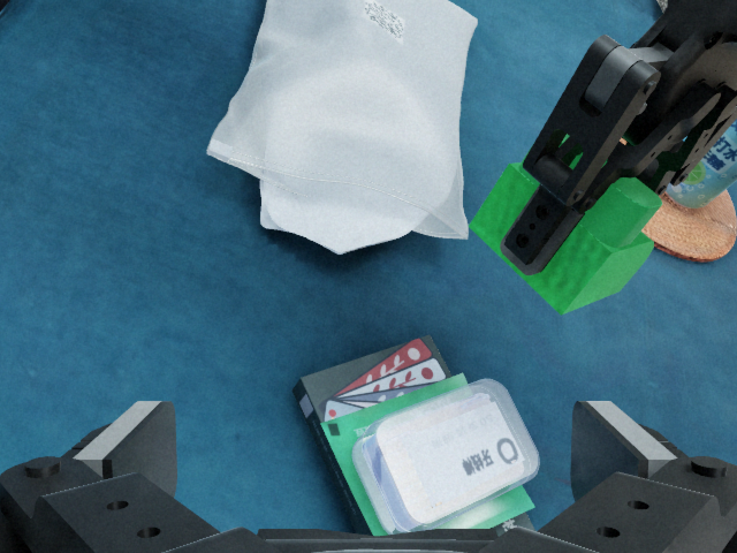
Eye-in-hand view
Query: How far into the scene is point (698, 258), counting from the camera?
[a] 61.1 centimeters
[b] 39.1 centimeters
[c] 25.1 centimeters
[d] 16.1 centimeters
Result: a
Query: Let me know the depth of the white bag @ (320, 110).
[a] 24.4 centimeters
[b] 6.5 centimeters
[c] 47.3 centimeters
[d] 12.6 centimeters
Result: c
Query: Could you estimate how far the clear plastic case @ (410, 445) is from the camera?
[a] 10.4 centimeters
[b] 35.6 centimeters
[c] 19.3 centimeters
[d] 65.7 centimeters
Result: b
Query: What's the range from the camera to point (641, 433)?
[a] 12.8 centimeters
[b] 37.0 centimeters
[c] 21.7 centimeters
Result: a
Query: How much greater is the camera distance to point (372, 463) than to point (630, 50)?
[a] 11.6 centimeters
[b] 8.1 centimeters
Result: a
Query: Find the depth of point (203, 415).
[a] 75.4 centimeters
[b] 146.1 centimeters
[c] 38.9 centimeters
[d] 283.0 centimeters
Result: c
